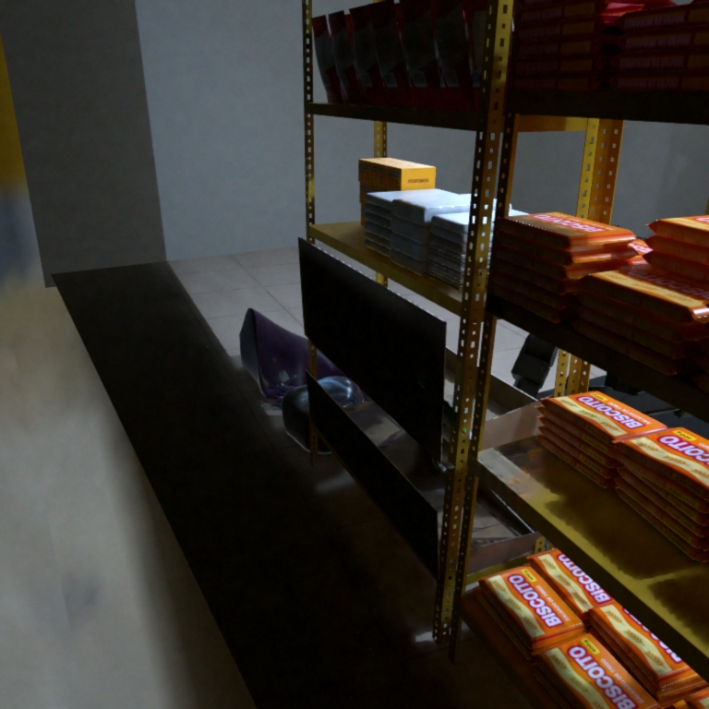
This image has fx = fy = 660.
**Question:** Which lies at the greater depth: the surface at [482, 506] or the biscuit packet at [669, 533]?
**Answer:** surface at [482, 506]

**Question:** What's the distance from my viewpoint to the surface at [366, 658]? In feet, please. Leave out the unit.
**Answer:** 5.3

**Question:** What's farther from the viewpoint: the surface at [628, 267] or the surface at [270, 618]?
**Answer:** surface at [270, 618]

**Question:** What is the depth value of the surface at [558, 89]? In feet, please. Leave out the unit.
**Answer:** 3.2

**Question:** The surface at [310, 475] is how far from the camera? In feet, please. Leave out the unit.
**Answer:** 7.8

